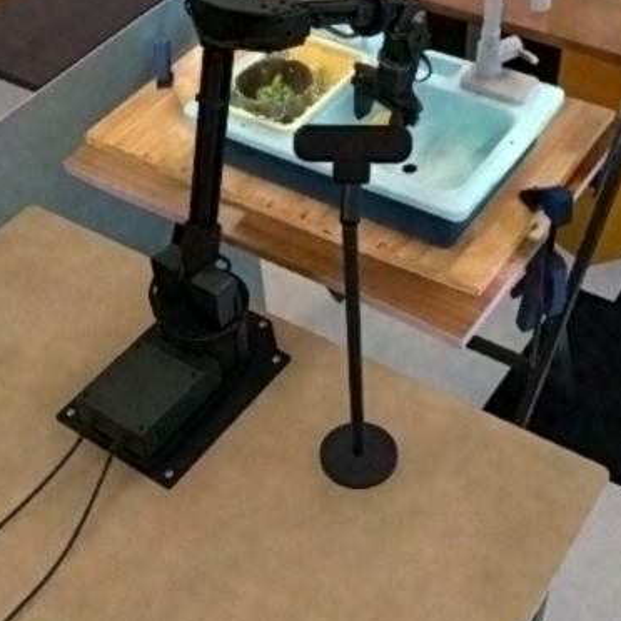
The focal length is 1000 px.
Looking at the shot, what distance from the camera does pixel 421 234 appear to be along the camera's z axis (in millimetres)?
1138

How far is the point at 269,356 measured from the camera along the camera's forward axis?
1067 mm

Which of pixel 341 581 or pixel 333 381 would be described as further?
pixel 333 381

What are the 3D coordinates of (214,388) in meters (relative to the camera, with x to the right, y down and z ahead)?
(-0.098, 0.080, 1.022)

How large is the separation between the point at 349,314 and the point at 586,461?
303 millimetres

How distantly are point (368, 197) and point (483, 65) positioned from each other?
217 mm

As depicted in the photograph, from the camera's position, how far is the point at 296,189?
1.216m

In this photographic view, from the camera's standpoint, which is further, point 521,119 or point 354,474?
point 521,119

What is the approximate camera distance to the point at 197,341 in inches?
39.11

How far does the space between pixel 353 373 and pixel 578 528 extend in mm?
253

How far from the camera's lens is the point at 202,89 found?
2.915ft

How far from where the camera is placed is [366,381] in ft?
3.422

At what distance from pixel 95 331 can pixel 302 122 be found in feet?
1.117

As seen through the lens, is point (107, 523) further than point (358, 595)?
Yes

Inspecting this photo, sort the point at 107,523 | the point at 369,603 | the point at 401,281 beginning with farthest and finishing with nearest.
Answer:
the point at 401,281 > the point at 107,523 > the point at 369,603

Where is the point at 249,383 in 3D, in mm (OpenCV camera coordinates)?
(-64, 76, 1044)

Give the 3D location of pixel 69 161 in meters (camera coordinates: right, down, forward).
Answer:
(-0.318, -0.197, 1.319)

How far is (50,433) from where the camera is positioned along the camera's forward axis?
1020 millimetres

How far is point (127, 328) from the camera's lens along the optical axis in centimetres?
111.7

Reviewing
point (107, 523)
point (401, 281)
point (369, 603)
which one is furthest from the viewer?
point (401, 281)

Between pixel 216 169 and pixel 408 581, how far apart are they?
0.414 m

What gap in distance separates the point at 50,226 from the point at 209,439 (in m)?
0.409

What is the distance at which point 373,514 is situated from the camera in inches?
36.65
